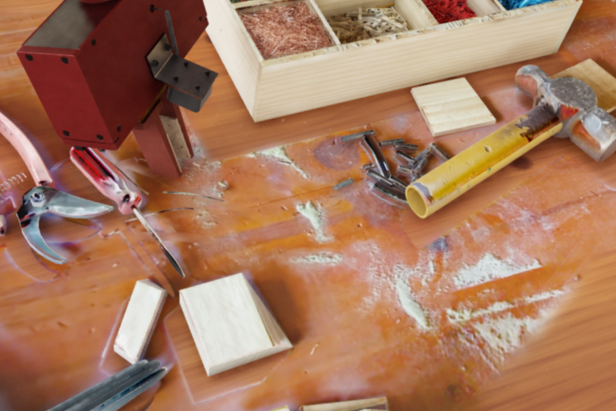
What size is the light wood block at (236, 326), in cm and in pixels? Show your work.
Real size ≈ 6.0 cm
Edge pixels: (220, 279), (249, 361)
Size in pixels = √((249 − 220)² + (361 − 279)²) = 87 px
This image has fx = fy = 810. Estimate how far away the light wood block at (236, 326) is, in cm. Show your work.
Depth = focal length × real size / size in pixels = 810 × 6.0 / 87 = 55.9 cm
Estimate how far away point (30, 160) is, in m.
0.594
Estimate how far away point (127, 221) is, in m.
0.587
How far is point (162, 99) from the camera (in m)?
0.582
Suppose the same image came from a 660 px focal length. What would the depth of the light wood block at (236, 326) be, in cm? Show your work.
Depth = focal length × real size / size in pixels = 660 × 6.0 / 87 = 45.5 cm
